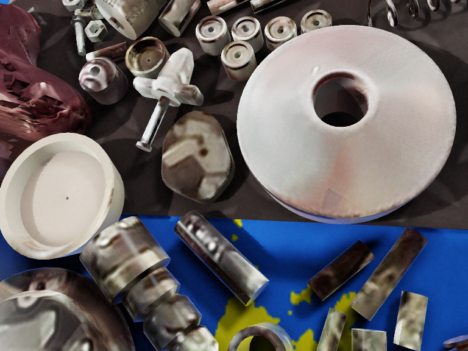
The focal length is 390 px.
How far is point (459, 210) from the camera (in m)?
0.20
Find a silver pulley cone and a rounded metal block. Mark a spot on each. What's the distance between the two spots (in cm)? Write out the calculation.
Silver pulley cone: at (352, 70), depth ≈ 19.7 cm
Rounded metal block: at (193, 177), depth ≈ 23.0 cm
Gap across the image ≈ 9.9 cm
Depth gap = 23.0 - 19.7 = 3.3 cm
Straight-line distance = sqrt(gap across the image^2 + depth gap^2) = sqrt(9.9^2 + 3.3^2) = 10.4 cm
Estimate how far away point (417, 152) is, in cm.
18.6
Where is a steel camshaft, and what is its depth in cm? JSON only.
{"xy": [136, 261], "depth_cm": 19.6}
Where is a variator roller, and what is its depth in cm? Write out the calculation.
Pixel: (237, 51)
Edge pixels: (233, 41), (244, 81)
Size in pixels = sqrt((244 - 233)^2 + (81 - 41)^2) = 41 px
Physical size ≈ 2.5 cm
Depth = focal length * physical size / size in pixels = 390 * 2.5 / 41 = 23.8 cm
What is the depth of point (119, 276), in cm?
19.3
